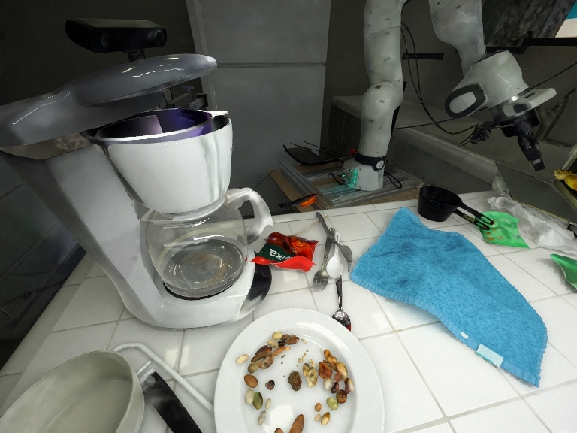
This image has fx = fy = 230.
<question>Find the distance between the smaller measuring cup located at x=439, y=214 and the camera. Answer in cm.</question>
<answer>Maybe 59.2 centimetres.</answer>
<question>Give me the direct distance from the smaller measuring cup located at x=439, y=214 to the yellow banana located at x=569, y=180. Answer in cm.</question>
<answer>roughly 38.8 centimetres</answer>
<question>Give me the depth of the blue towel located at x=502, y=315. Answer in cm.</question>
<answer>I'd say 36.7 centimetres.</answer>
